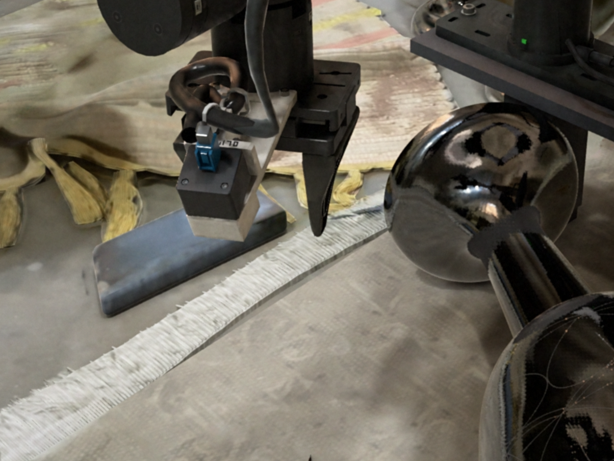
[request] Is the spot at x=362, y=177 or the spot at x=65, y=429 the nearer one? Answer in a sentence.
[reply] Comparing the spot at x=362, y=177 and the spot at x=65, y=429, the smaller distance from the camera belongs to the spot at x=65, y=429.
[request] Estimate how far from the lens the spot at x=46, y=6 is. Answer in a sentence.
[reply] From the viewpoint of this photo, the spot at x=46, y=6 is 1.61m away.
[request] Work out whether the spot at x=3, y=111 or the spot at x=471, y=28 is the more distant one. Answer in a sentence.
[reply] In terms of distance to the camera, between the spot at x=3, y=111 and the spot at x=471, y=28 the larger belongs to the spot at x=3, y=111.
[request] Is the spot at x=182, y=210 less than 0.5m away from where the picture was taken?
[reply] no
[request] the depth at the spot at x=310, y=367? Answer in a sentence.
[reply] Measured from the camera, the spot at x=310, y=367 is 1.05m away.
